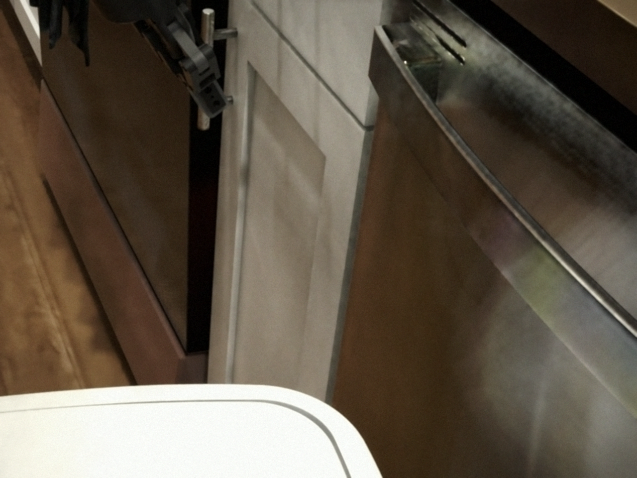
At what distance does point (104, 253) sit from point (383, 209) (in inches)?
34.19

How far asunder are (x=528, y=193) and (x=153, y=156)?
732 mm

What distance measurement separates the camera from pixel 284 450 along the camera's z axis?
28.07 inches

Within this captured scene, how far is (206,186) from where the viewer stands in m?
1.174

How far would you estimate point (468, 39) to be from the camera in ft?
2.150

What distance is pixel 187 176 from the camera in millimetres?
1163

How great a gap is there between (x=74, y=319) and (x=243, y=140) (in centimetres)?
70.4

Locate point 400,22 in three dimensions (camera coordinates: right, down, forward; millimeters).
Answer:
(56, -148, 728)

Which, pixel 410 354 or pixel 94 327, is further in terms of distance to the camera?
pixel 94 327

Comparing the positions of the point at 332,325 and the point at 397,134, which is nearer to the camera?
the point at 397,134

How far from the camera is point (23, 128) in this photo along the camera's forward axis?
2.099 m

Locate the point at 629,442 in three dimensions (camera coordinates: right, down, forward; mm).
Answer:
(169, 110, 576)

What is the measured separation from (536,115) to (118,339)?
3.506 feet

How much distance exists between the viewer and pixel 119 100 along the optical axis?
4.516 ft

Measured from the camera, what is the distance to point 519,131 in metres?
0.622

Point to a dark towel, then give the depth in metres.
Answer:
[79,21], 1.275 metres

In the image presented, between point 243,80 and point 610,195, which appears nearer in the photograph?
point 610,195

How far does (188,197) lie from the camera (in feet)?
3.864
